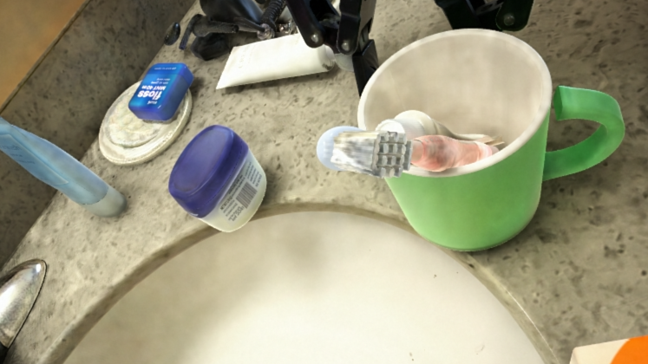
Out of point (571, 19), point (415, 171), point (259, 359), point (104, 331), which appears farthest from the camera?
point (259, 359)

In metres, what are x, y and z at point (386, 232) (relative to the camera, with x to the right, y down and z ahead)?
(0.041, 0.034, 0.329)

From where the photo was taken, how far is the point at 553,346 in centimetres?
22.8

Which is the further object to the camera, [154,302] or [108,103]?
[108,103]

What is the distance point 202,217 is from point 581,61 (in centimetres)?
23.9

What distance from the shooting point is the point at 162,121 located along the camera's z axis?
39.8 cm

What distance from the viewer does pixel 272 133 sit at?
1.167ft

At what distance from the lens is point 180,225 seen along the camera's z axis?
0.341 metres

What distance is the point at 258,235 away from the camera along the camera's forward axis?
1.241ft

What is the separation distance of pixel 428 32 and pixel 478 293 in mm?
181

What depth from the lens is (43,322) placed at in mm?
338

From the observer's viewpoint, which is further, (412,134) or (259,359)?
(259,359)

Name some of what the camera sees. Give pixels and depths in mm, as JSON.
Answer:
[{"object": "blue floss container", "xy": [168, 91], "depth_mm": 385}, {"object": "white tube", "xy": [279, 59], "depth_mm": 359}, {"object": "green mug", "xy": [455, 96], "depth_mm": 259}, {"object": "light blue tube", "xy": [5, 134], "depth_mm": 288}, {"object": "pink toothbrush", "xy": [401, 151], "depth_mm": 127}, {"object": "purple capped small container", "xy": [212, 165], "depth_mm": 281}]

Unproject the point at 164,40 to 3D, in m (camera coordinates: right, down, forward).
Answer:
(-0.140, -0.124, 0.422)

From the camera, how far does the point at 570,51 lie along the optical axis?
0.306m

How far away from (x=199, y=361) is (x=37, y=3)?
325 mm

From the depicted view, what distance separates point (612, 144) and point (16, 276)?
38.7 cm

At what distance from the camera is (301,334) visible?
40.2cm
